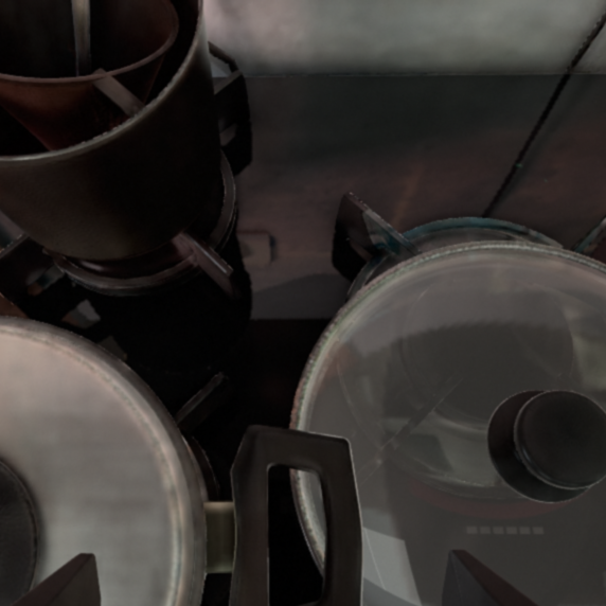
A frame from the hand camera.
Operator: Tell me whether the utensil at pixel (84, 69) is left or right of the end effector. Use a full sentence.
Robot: With respect to the fingers, the utensil at pixel (84, 69) is located on the left.
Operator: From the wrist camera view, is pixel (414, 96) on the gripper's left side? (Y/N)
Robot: N.
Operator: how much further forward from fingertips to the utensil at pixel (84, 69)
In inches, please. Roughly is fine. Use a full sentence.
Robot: Along the gripper's pointing direction, the utensil at pixel (84, 69) lies ahead of the fingertips by 10 in.
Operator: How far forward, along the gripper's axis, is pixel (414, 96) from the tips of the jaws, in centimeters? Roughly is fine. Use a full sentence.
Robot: Looking down the gripper's axis, the fingertips are behind pixel (414, 96) by 39 cm.
